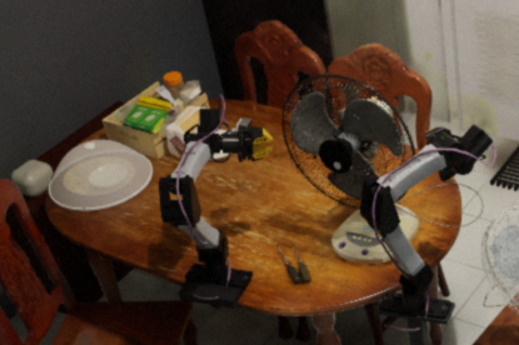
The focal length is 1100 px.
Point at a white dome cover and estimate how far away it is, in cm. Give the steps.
Location: (93, 174)
Edges: (53, 175), (152, 175)
Apparent span = 152 - 53 = 99 px
True span ≈ 32.5 cm
Depth = focal length × true span / apparent span = 1100 × 32.5 / 99 = 361.1 cm
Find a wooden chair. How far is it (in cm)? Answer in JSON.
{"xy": [100, 335], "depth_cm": 362.8}
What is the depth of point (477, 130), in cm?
287.2
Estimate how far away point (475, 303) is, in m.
4.229
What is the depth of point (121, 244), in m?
3.482
